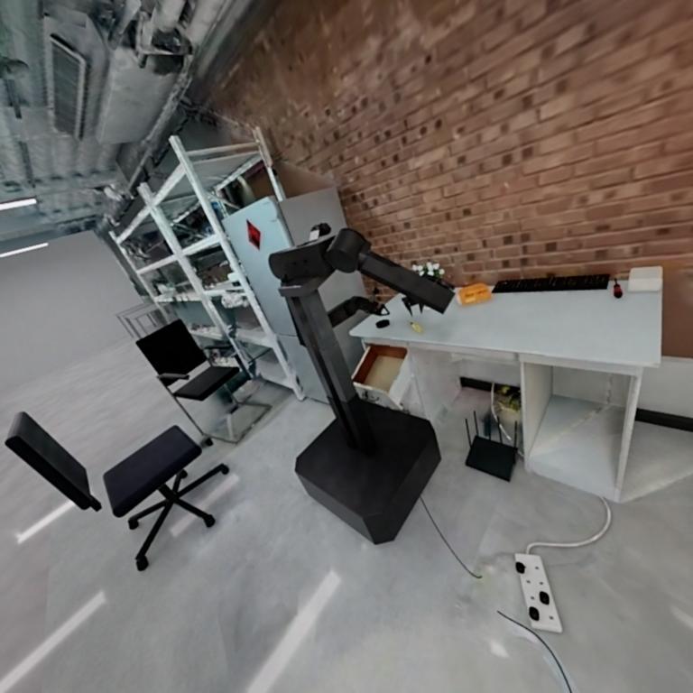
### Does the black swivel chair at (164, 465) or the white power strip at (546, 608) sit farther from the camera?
The black swivel chair

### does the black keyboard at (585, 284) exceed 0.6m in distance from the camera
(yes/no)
Yes

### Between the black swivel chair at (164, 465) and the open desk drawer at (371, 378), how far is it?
1.24m

